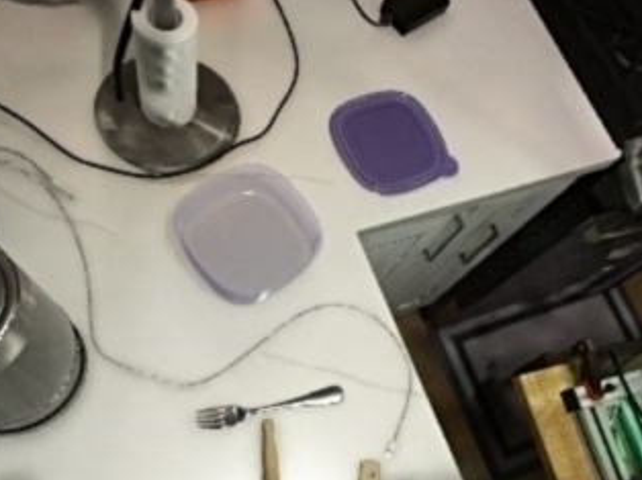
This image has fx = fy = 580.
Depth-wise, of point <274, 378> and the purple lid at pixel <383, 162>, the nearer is point <274, 378>.
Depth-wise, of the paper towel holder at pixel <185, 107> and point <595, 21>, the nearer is the paper towel holder at pixel <185, 107>.
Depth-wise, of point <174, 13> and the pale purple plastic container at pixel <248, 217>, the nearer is point <174, 13>.
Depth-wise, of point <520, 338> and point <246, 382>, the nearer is point <246, 382>.
